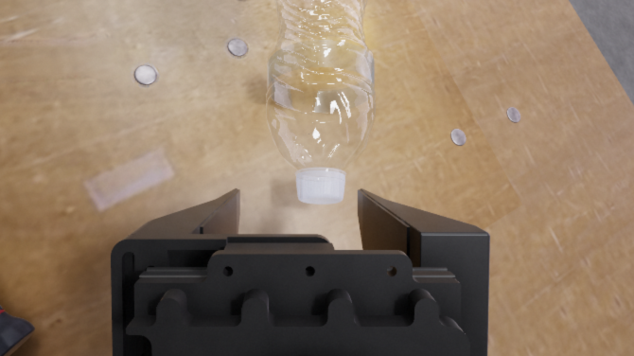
Alignment to the clear bottle at (325, 44), two components please: lateral and vertical.
Answer: 16 mm right / 81 mm up
Alignment to the spot at pixel (493, 228), two components please: lateral and vertical.
Answer: 144 mm right / 40 mm down
Alignment to the spot at pixel (90, 341), two components please: lateral and vertical.
Answer: 105 mm left / 72 mm down
